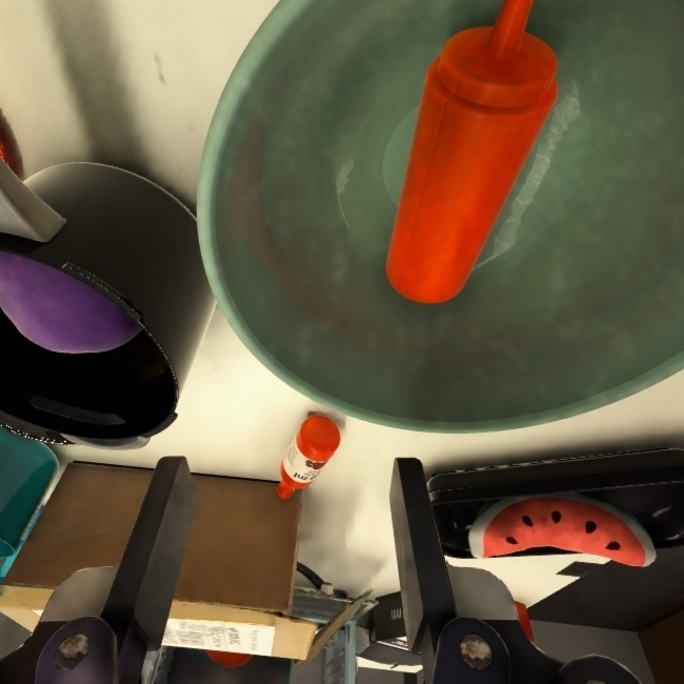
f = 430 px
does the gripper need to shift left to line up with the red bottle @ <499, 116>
no
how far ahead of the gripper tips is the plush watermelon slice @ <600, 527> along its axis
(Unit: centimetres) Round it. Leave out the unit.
11
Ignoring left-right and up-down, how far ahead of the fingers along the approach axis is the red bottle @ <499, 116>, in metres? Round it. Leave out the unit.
0.05
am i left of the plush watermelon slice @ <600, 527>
yes
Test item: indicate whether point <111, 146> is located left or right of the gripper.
left
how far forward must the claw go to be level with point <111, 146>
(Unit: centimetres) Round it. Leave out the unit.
13
